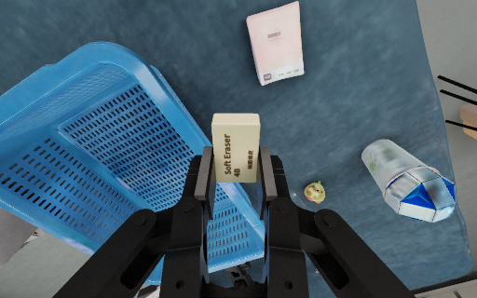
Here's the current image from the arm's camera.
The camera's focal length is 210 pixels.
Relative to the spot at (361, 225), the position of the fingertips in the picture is higher.
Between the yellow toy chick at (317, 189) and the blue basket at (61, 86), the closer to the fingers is the blue basket.
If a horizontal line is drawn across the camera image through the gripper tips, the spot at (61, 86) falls above it.
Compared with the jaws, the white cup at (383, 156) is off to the right.
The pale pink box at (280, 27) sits 220 millimeters from the camera.
